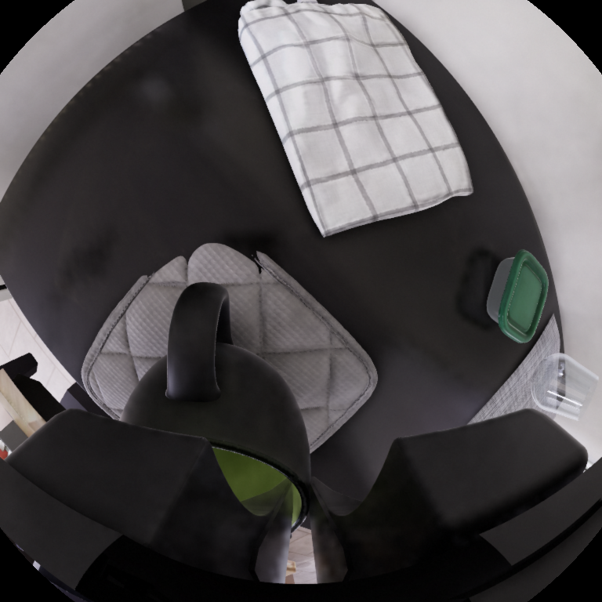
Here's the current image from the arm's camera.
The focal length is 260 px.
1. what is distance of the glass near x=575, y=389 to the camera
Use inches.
Approx. 7.5 inches
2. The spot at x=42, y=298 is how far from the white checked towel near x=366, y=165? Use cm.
Approx. 29.8 centimetres
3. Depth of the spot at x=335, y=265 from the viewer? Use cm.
Approx. 19.3 centimetres
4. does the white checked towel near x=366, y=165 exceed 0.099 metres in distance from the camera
Yes
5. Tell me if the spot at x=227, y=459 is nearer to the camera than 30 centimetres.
Yes
